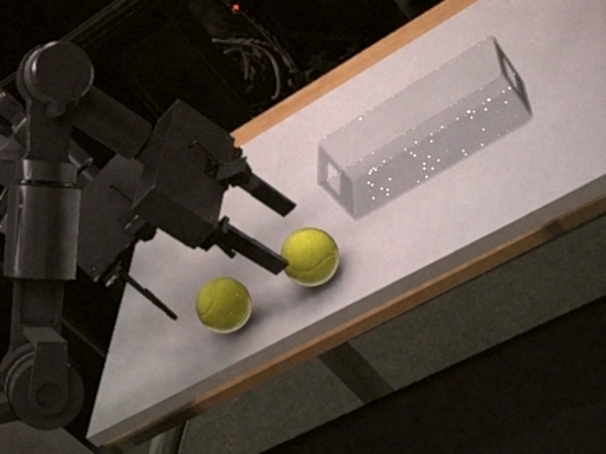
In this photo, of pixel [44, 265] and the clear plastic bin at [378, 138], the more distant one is the clear plastic bin at [378, 138].
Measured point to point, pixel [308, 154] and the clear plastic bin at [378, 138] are 0.19 m apart.
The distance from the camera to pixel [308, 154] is 1.56 m.
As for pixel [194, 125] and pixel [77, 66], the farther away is pixel [194, 125].
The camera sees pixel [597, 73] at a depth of 1.25 m.
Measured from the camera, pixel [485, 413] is 1.27 m away.
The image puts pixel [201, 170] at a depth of 1.23 m.
